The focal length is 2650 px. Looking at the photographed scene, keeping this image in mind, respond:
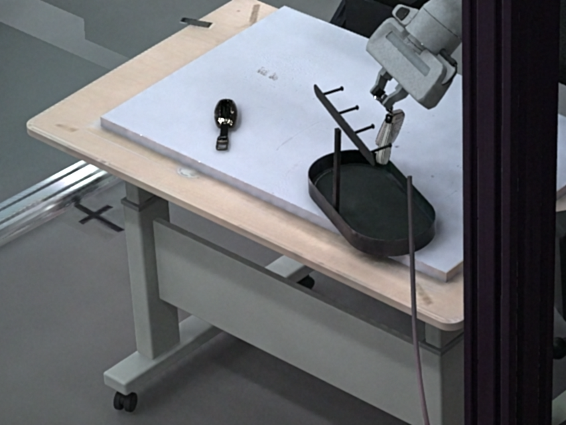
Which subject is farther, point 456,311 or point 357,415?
point 357,415

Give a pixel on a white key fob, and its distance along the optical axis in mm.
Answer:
[384, 137], 4446 mm

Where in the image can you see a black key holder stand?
(366, 212)

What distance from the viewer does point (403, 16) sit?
441.2cm

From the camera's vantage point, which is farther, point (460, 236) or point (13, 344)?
point (13, 344)

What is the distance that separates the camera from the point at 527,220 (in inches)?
123.78

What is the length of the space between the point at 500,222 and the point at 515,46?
253mm

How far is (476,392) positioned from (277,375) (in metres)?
1.848

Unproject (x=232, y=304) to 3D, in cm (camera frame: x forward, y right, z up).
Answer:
(486.9, -9.3, -16.9)

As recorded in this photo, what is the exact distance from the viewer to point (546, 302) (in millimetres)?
3243

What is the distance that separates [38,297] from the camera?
5.410 meters

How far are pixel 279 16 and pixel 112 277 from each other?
0.739 m

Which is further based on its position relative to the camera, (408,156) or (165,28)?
(165,28)

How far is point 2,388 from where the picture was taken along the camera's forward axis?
16.936 ft

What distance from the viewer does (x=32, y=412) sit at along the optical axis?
200.67 inches

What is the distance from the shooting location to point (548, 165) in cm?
312.8

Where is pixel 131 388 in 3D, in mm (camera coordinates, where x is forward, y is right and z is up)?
(5038, -288, -335)

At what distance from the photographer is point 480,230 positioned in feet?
10.406

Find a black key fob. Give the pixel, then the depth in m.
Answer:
(230, 119), 4.712 m

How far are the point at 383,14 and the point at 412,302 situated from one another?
140.2 centimetres
